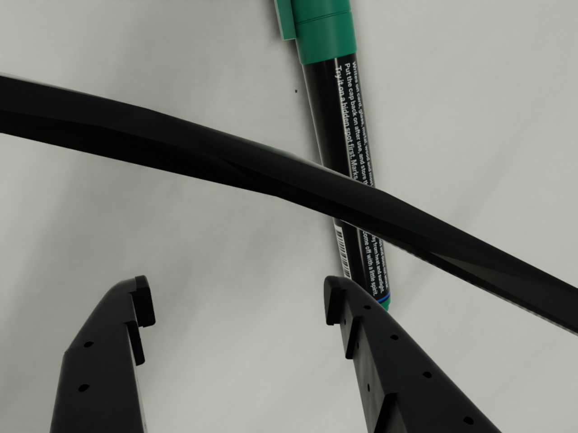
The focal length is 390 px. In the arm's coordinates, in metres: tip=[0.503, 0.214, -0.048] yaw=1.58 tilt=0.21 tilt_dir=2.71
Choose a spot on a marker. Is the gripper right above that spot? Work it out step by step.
Marker: at (342, 108)
Where the gripper would land: (261, 221)
Offset right in the picture ≈ 0.020 m
Offset up in the picture ≈ 0.044 m
Picture right, in the arm's axes = (cos(yaw), sin(yaw)) = (cos(1.58), sin(1.58)) = (-0.009, 1.000)
Picture up, in the arm's axes = (-sin(yaw), cos(yaw)) = (-1.000, -0.009)
Move = offset right × picture right + offset up × picture up = 0.020 × (-0.009, 1.000) + 0.044 × (-1.000, -0.009) = (-0.044, 0.020) m
Goal = tip + move = (0.503, 0.214) + (-0.044, 0.020) = (0.459, 0.234) m
Length of the move = √((-0.044)² + 0.020²) = 0.048 m
Lined up (within 0.02 m)? 0.048 ≥ 0.02, so no
